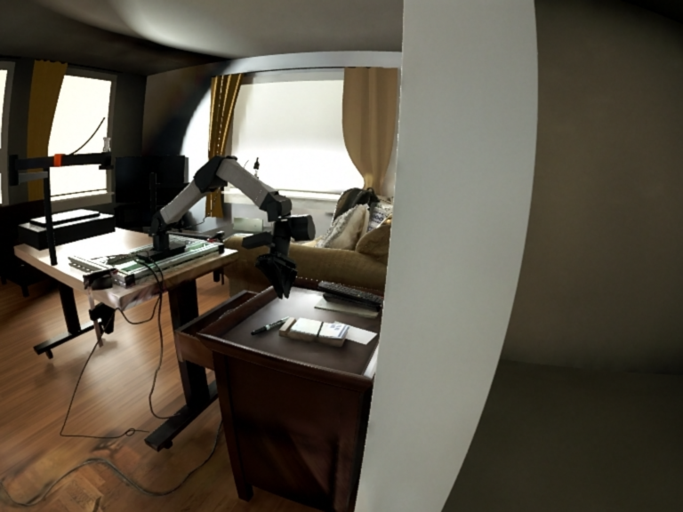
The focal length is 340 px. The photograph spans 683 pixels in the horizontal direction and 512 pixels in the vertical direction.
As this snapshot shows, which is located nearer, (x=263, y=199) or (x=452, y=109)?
(x=452, y=109)

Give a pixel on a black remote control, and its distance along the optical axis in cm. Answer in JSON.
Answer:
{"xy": [326, 289], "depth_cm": 102.0}

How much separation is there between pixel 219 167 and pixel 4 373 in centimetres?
185.5

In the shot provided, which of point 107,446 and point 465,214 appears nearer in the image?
point 465,214

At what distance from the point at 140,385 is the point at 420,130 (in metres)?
1.774

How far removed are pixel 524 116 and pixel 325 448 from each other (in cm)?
79.8

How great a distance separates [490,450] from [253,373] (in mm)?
1109

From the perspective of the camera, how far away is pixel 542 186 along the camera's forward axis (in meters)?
1.651

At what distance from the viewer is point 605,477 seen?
0.903 metres

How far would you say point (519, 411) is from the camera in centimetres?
143.4

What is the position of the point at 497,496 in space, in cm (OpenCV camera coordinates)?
(58.3, 89.9, 94.6)

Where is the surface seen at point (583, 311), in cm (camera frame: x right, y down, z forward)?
(150.1, 34.4, 170.4)

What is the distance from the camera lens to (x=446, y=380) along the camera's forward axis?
14.87 inches

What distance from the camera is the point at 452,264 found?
34.7 cm

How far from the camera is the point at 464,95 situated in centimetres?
30.3

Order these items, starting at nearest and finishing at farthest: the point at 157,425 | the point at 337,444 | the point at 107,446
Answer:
the point at 337,444 < the point at 107,446 < the point at 157,425

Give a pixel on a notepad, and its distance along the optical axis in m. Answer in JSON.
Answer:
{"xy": [301, 326], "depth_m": 0.834}

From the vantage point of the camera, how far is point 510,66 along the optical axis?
27.9 centimetres

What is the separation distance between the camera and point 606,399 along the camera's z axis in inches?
55.87
